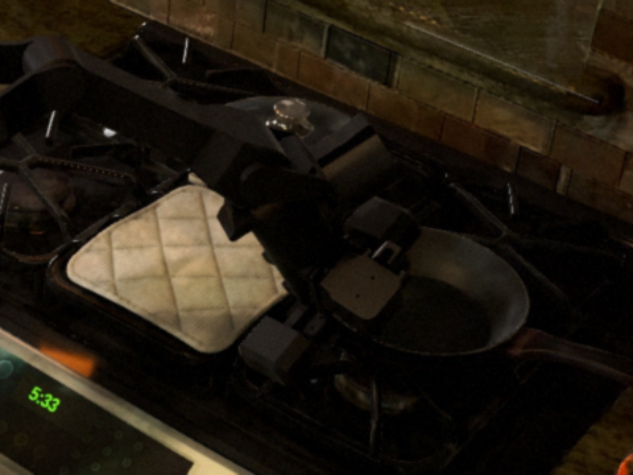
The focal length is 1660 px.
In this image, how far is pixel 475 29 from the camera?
184.4 centimetres

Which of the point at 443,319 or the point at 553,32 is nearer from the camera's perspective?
the point at 443,319

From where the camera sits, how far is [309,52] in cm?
200.6

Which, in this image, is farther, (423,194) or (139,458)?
(423,194)

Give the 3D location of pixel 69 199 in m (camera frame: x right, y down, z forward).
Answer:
(-0.259, -0.039, 1.741)

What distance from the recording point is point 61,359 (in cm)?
153.8

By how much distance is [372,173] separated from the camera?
4.391ft

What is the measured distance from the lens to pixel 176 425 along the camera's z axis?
4.859 feet

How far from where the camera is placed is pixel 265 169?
4.209ft

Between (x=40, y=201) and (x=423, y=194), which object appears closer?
(x=40, y=201)

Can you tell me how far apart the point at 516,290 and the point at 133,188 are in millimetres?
418

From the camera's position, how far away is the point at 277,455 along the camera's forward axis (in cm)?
146.4

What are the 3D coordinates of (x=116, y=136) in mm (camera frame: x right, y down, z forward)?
(-228, -115, 1897)

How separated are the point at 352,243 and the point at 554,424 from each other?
0.895 feet

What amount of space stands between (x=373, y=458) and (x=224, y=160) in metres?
0.321

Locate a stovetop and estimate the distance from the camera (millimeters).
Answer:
(567, 322), 1625 millimeters

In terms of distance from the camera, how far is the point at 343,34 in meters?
1.965

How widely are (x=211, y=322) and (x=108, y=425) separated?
13.1 centimetres
